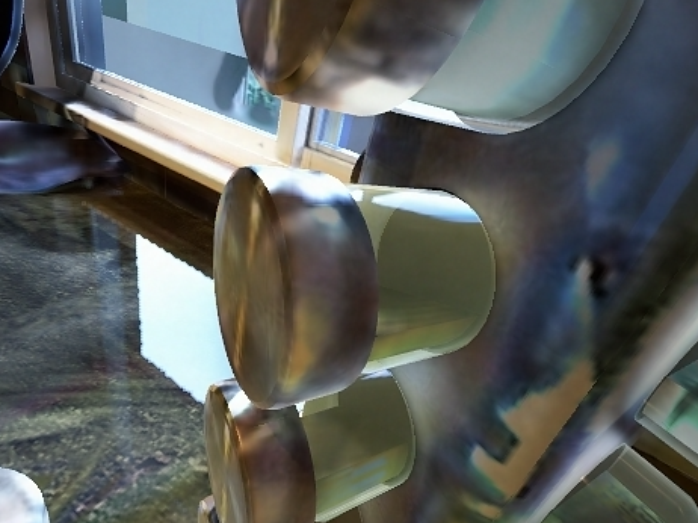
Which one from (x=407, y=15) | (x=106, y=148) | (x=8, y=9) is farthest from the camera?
(x=106, y=148)

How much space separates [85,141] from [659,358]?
0.720 meters

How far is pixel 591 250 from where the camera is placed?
64 mm

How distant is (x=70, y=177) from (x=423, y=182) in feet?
1.854

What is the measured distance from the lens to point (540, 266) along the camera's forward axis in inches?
2.83

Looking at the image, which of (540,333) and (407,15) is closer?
(407,15)

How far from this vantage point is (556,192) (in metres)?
0.069

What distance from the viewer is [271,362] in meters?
0.060

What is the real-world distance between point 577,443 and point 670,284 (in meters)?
0.038

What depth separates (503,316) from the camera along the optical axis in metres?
0.079

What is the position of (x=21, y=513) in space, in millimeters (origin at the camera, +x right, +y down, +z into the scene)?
(-93, 72, 105)

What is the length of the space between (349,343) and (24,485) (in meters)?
0.123

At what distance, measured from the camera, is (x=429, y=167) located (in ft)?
0.316

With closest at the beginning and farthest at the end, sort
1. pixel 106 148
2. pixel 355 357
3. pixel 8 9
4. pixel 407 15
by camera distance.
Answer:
pixel 407 15
pixel 355 357
pixel 8 9
pixel 106 148

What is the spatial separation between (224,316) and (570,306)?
71 mm

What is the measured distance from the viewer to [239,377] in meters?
0.077

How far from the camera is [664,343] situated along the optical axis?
2.50 inches

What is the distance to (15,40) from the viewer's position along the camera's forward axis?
1.594 feet

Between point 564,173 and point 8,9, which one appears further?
point 8,9

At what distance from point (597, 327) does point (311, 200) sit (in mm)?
55

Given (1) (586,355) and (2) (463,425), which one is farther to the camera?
(2) (463,425)

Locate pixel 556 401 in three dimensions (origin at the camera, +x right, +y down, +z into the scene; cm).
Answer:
(4.2, 2.8, 7.2)

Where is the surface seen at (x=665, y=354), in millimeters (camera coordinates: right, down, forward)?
(59, 17, 66)
